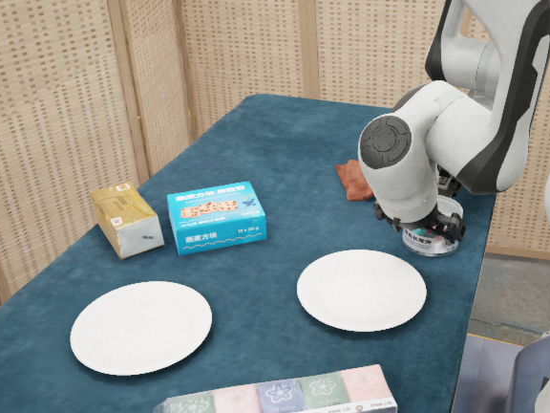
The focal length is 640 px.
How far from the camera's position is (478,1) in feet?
2.29

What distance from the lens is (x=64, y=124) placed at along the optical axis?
168.3 centimetres

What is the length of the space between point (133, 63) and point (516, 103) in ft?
4.10

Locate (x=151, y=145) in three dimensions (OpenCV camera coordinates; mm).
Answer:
(-370, -182, 1951)

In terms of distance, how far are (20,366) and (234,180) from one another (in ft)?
1.96

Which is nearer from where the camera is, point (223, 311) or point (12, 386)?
point (12, 386)

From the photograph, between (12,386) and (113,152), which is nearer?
(12,386)

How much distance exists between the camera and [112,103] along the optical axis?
1.76 metres

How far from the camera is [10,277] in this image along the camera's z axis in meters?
1.73

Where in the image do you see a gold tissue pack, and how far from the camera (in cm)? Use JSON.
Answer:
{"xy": [137, 233], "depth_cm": 113.1}

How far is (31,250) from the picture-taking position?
1.74 metres

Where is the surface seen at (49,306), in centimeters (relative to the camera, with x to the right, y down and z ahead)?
(-35.8, 15.8, 104.2)

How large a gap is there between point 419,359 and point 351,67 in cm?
137.8

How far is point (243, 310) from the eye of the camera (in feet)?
3.31

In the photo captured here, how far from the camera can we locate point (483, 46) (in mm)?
1197

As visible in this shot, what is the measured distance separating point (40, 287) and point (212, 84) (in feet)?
4.39

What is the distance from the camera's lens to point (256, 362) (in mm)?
910

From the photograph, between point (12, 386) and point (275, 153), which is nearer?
point (12, 386)

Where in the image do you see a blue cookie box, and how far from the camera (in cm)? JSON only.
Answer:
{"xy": [204, 216], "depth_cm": 115.6}
